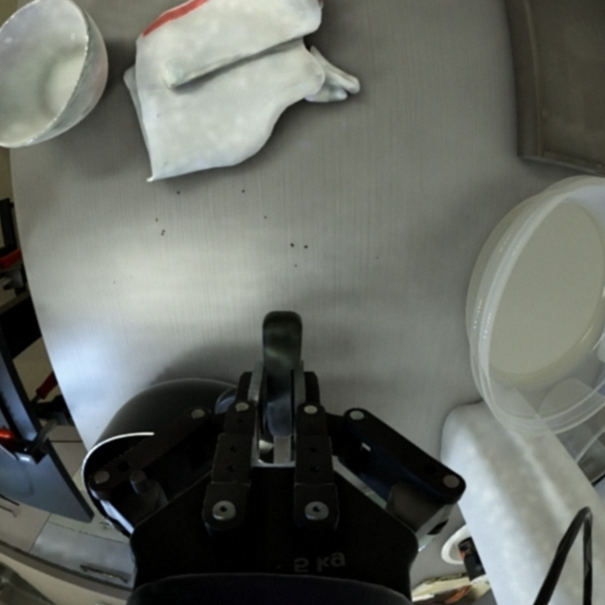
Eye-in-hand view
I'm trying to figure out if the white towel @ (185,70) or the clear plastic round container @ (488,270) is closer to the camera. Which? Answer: The white towel.
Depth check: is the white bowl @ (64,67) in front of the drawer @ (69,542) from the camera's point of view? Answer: Yes.
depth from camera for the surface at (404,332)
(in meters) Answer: Approximately 0.327m.
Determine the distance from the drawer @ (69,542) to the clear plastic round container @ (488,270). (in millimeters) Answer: Approximately 1398mm.
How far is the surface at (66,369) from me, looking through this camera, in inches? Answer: Approximately 13.3in.
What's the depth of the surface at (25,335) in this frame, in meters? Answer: Approximately 0.411m.
